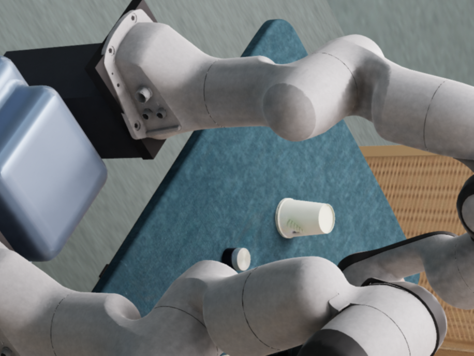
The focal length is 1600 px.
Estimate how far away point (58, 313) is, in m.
2.254
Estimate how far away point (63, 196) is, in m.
2.462
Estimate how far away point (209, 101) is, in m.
2.526
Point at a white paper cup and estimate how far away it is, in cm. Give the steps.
Pixel: (292, 219)
Edges: (277, 218), (334, 218)
Apparent size = 334 - 277 = 57 px
Physical size ≈ 10.5 cm
Distance = focal length * physical size / apparent size = 1600 * 10.5 / 57 = 294.7 cm
